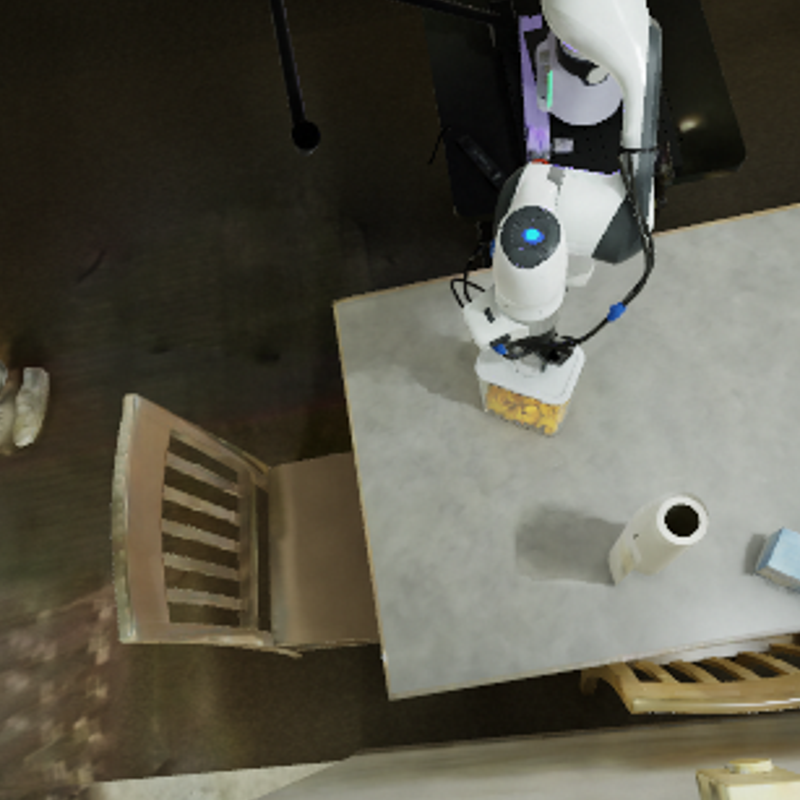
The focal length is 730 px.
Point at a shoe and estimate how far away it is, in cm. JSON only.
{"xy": [22, 431], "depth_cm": 222.0}
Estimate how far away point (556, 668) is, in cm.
119.3
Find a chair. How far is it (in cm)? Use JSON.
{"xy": [308, 561], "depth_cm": 160.7}
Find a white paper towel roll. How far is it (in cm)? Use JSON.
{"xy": [668, 517], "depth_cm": 104.2}
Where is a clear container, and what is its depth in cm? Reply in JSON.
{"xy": [540, 413], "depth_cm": 119.9}
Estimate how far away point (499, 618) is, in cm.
122.6
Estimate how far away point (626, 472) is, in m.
1.27
